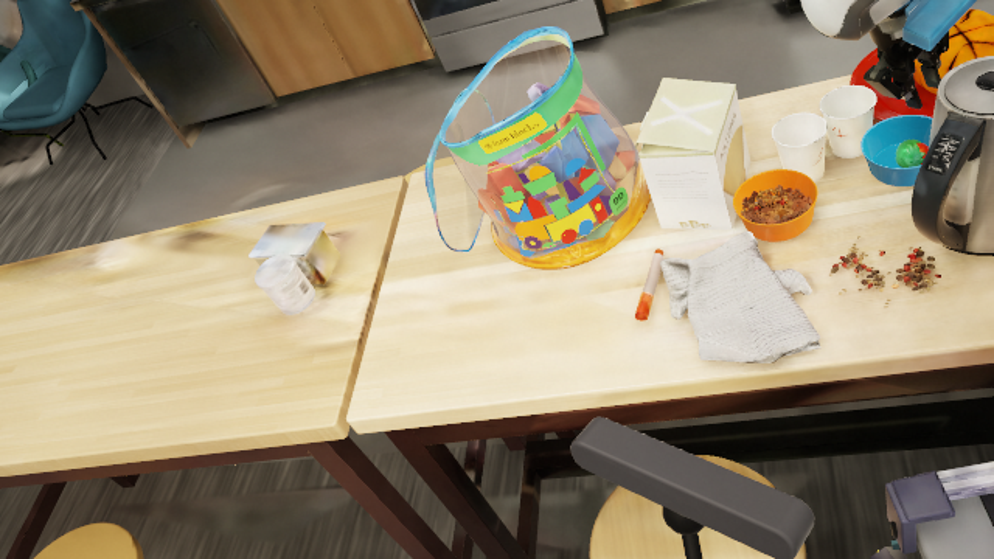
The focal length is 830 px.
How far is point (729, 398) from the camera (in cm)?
116.4
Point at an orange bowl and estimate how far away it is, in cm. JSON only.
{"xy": [768, 235], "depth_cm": 121.2}
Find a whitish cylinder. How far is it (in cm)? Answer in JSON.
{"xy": [295, 291], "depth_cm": 148.5}
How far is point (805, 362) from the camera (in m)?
1.074
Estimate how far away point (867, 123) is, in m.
1.234
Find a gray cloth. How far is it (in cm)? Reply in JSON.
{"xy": [726, 300], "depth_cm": 116.0}
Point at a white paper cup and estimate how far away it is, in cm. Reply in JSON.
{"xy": [839, 115], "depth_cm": 129.7}
